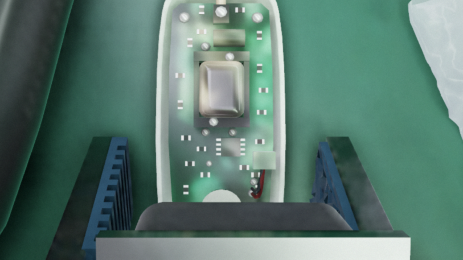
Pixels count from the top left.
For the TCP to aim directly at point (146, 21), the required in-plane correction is 21 mm left and 31 mm up.
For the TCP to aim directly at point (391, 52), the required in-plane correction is 50 mm right and 23 mm up.
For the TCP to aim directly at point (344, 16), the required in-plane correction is 37 mm right and 32 mm up.
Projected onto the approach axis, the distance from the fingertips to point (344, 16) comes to 34 mm.
